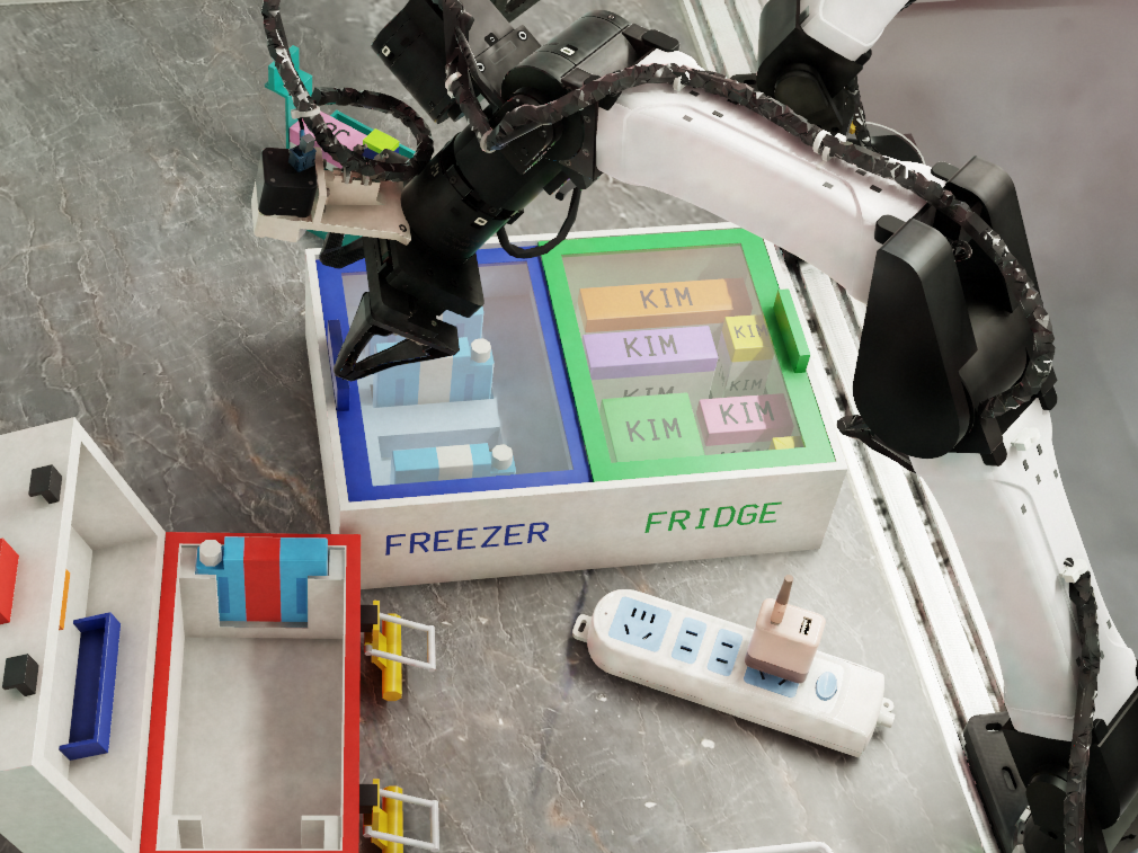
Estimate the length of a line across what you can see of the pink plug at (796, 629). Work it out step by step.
Actual span ≈ 4.0 cm
Opposite edges: (758, 617), (821, 638)
Span in pixels = sqrt((821 - 758)^2 + (638 - 617)^2) = 66 px
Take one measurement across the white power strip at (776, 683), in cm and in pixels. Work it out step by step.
Actual span ≈ 21.2 cm
Opposite edges: (578, 617), (893, 722)
Span in pixels = sqrt((893 - 578)^2 + (722 - 617)^2) = 332 px
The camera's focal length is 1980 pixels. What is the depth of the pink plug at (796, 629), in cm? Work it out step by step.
Depth = focal length * actual span / span in pixels = 1980 * 4.0 / 66 = 120.0 cm
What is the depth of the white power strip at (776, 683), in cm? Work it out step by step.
Depth = focal length * actual span / span in pixels = 1980 * 21.2 / 332 = 126.4 cm
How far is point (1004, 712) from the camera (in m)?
1.262
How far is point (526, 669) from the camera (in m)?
1.275
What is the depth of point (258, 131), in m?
1.567
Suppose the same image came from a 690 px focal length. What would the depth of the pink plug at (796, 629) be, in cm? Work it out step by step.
Depth = focal length * actual span / span in pixels = 690 * 4.0 / 66 = 41.8 cm
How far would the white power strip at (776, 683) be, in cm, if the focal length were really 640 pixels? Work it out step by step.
Depth = focal length * actual span / span in pixels = 640 * 21.2 / 332 = 40.9 cm
